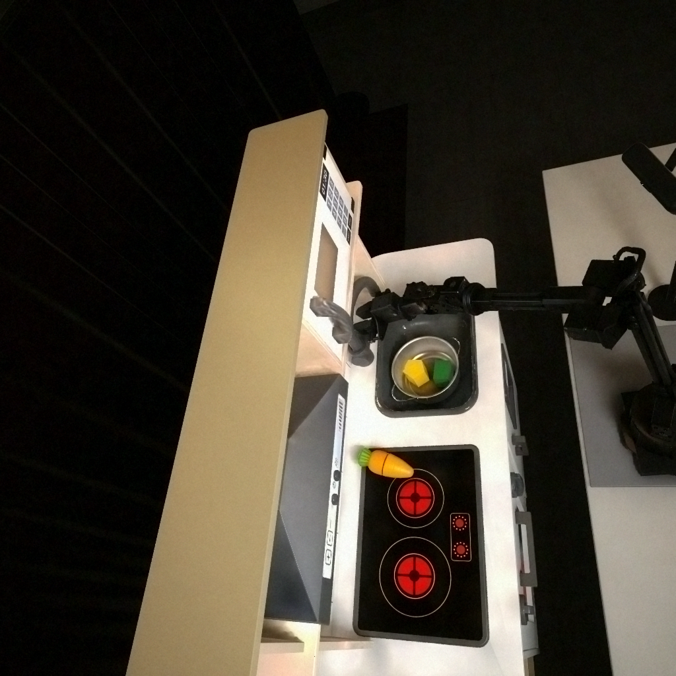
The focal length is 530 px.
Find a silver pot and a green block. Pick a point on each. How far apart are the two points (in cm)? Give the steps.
Silver pot: at (428, 390), depth ≈ 97.0 cm
Green block: at (445, 370), depth ≈ 93.2 cm
Offset in the image plane ≈ 4.6 cm
Depth offset = 97.0 − 93.2 = 3.8 cm
Total distance = √(offset in the image plane² + depth offset²) = √(4.6² + 3.8²) = 6.0 cm
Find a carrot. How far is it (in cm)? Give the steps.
Pixel: (397, 468)
Edges: (383, 464), (413, 469)
Apparent size = √((413 − 383)² + (469 − 464)²) = 30 px
True size ≈ 4.8 cm
Depth = focal length × true size ÷ apparent size = 530 × 4.8 ÷ 30 = 84.8 cm
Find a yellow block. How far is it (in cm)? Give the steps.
Pixel: (418, 377)
Edges: (408, 359), (423, 383)
Apparent size = √((423 − 408)² + (383 − 359)²) = 28 px
True size ≈ 5.4 cm
Depth = focal length × true size ÷ apparent size = 530 × 5.4 ÷ 28 = 102.2 cm
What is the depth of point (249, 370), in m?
0.558
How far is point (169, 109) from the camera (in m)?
1.683
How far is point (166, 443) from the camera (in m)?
1.630
